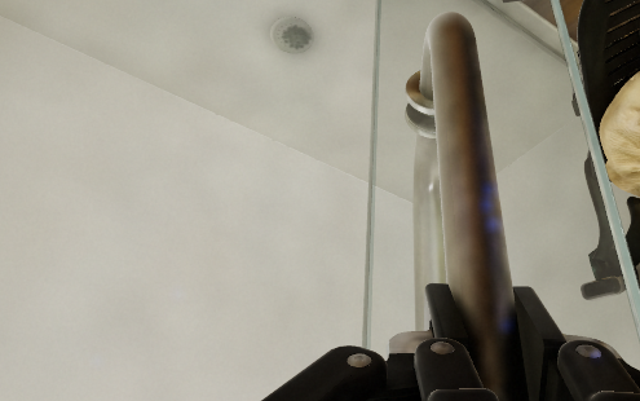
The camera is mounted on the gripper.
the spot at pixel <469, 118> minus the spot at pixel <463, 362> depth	2.9 in
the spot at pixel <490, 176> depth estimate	7.0 in
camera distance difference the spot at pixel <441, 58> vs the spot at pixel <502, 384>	3.0 in
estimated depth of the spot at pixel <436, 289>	6.2 in
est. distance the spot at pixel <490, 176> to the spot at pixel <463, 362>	3.1 in
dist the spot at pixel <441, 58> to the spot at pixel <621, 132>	28.5 in
